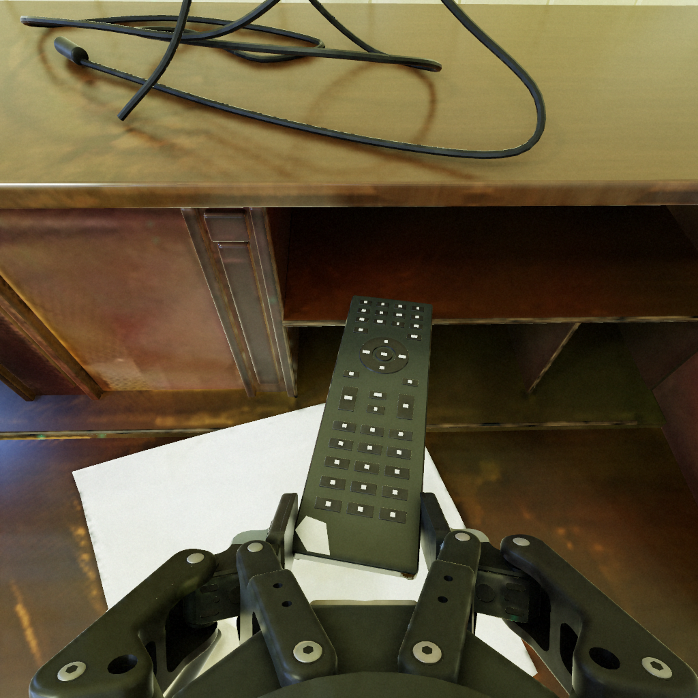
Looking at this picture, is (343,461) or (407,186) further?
(407,186)

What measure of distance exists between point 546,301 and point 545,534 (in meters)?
0.193

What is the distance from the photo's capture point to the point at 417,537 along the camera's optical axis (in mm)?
176

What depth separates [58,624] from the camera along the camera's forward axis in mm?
325

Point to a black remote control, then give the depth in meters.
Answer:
(371, 437), 0.207 meters

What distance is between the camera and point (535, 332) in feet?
1.334

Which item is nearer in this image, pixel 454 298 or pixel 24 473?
pixel 454 298

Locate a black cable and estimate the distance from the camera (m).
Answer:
(238, 48), 0.251 m

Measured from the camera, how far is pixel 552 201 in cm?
24.5

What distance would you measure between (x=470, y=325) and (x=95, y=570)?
40.7cm

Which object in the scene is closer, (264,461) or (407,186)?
(407,186)

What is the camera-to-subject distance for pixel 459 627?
0.101 meters

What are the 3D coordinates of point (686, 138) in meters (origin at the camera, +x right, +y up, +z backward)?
(0.201, 0.125, -0.262)

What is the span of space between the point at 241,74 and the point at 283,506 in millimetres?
283

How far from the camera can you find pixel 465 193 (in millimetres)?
239

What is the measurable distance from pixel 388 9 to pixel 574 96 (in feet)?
0.607

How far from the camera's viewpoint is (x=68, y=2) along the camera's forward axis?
14.59 inches

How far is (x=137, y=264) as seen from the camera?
0.288m

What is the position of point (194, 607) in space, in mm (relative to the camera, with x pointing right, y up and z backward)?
(-47, -79, -135)
